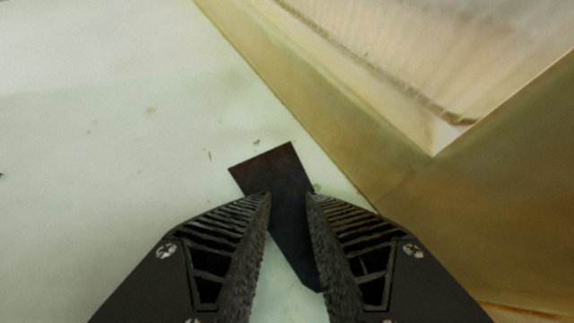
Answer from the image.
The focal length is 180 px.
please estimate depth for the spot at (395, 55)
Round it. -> Around 8 cm.
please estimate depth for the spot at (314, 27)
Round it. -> Around 11 cm.
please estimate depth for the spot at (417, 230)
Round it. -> Around 8 cm.
